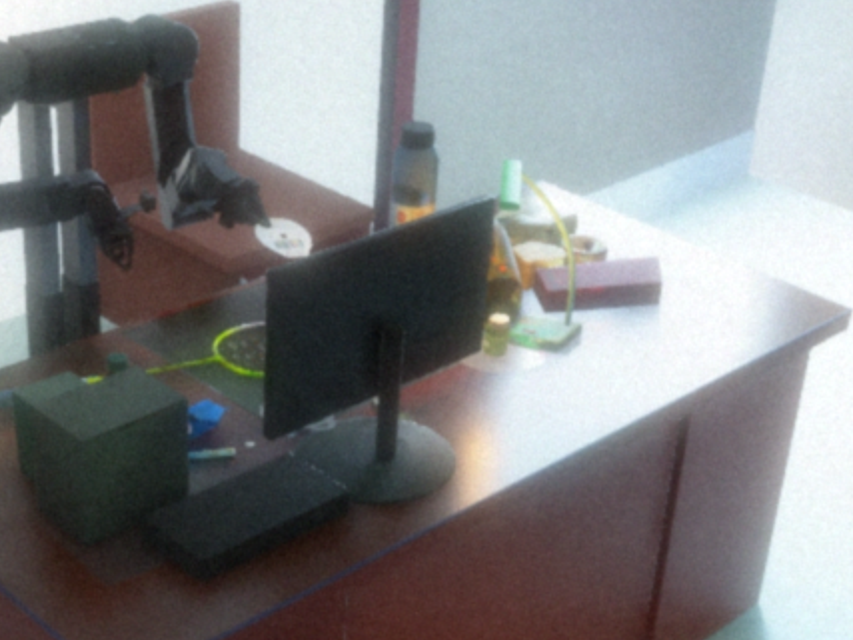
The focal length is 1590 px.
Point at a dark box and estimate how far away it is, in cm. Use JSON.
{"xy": [96, 451], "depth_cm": 236.0}
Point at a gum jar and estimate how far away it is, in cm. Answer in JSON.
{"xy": [492, 337], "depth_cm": 299.9}
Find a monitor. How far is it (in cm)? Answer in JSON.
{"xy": [324, 353], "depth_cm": 247.3}
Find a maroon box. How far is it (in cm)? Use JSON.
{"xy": [592, 291], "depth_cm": 319.8}
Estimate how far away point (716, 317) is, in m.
3.225
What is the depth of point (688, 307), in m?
3.258
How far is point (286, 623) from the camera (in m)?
2.352
